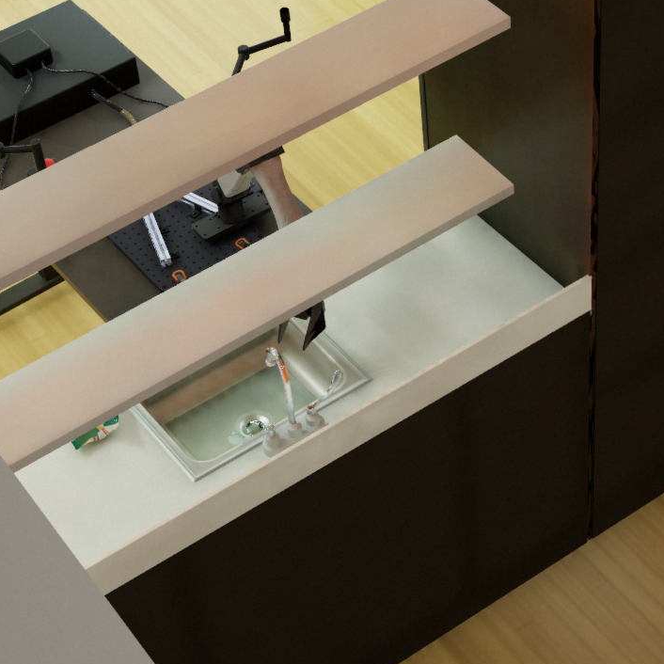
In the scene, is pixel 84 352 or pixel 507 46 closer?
pixel 84 352

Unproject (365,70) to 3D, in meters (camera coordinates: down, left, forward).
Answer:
(-0.495, -0.063, 3.638)

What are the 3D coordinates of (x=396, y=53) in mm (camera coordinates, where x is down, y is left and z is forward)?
(-531, -123, 3666)

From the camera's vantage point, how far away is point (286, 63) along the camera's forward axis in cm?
367.0

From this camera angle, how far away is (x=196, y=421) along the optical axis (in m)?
4.462

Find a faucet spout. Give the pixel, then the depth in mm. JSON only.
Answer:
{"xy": [270, 361], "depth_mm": 4172}

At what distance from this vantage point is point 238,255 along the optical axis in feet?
12.894

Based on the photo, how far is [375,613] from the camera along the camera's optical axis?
4647mm

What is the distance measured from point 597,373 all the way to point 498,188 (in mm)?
784

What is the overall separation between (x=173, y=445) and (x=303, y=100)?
100.5cm

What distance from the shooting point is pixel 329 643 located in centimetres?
460.2

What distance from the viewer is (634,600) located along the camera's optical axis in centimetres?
491.8

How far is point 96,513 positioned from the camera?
4146 mm

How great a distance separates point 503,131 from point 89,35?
4.575ft

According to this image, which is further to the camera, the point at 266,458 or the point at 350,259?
the point at 266,458

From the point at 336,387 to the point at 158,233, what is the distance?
2.092 ft

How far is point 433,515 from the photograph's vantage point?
4.554 meters

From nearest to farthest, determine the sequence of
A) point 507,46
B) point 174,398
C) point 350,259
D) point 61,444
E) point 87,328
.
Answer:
point 61,444 < point 350,259 < point 507,46 < point 174,398 < point 87,328
